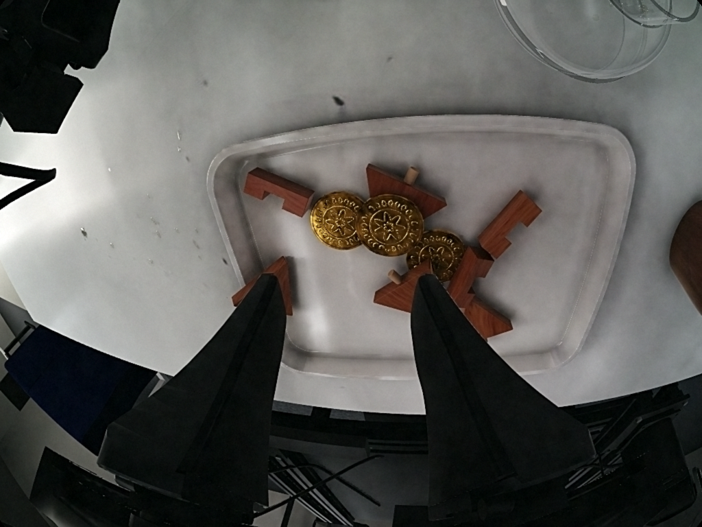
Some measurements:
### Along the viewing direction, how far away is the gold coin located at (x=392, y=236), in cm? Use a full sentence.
Measured from the camera, the gold coin located at (x=392, y=236) is 15.2 centimeters away.

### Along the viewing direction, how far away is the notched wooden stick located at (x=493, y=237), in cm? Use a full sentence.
Measured from the camera, the notched wooden stick located at (x=493, y=237) is 14.0 centimeters away.

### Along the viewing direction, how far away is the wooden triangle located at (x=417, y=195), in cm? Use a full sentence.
Measured from the camera, the wooden triangle located at (x=417, y=195) is 14.0 centimeters away.

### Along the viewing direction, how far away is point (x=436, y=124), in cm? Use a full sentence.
Measured from the camera, point (x=436, y=124) is 11.5 centimeters away.

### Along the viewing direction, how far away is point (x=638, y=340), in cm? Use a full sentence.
Measured from the camera, point (x=638, y=340) is 17.3 centimeters away.

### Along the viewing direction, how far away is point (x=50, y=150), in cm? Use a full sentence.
Measured from the camera, point (x=50, y=150) is 17.3 centimeters away.

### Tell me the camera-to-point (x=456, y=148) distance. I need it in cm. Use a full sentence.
Looking through the camera, point (x=456, y=148) is about 13.3 centimeters away.

